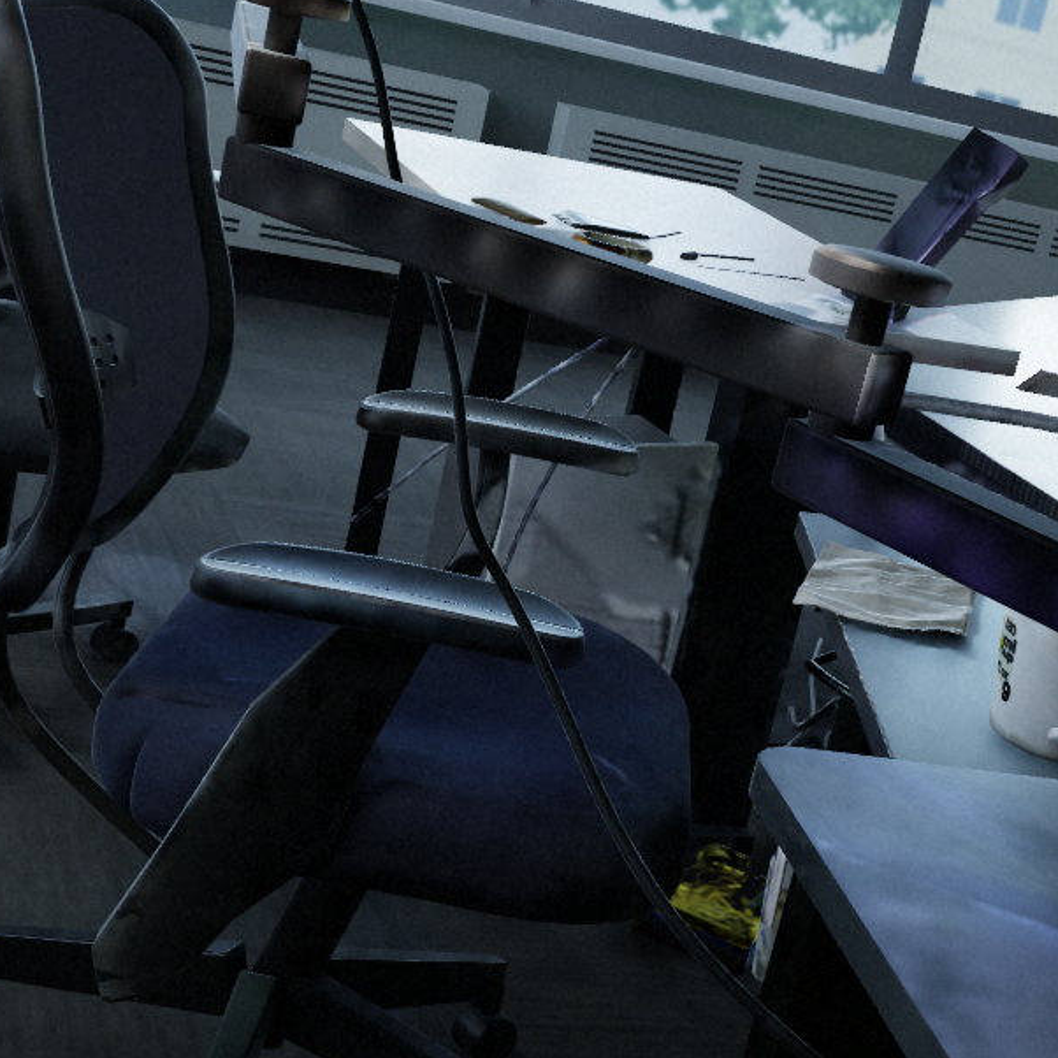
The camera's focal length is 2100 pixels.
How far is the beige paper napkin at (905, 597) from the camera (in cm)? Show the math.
Real size: about 10.5 cm
Edge pixels: (808, 571), (969, 614)
Size in pixels = sqrt((969 - 808)^2 + (614 - 571)^2) = 167 px
Depth = focal length * real size / size in pixels = 2100 * 10.5 / 167 = 132.0 cm
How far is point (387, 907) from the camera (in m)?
2.284
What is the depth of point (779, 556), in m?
2.503
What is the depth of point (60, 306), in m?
1.345
